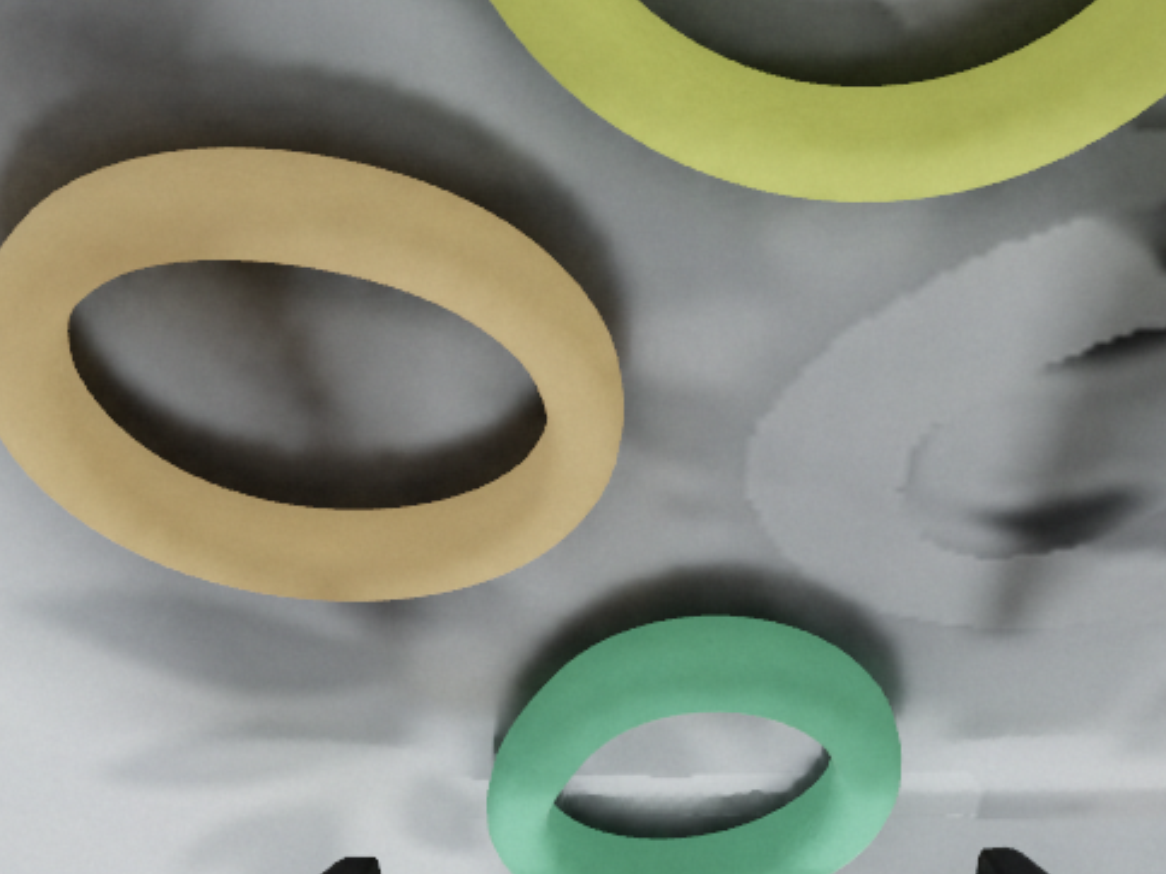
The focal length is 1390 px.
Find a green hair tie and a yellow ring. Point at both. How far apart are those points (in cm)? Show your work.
Green hair tie: pixel (841, 713), depth: about 11.4 cm
Yellow ring: pixel (960, 138), depth: about 7.5 cm
Offset across the image: about 3.5 cm
Depth offset = 11.4 - 7.5 = 3.9 cm
Straight-line distance = sqrt(offset across the image^2 + depth offset^2) = sqrt(3.5^2 + 3.9^2) = 5.2 cm
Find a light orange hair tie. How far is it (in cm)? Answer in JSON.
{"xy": [473, 533], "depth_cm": 10.0}
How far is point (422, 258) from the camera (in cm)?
8.0
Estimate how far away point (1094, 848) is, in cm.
14.6
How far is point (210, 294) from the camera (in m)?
0.091
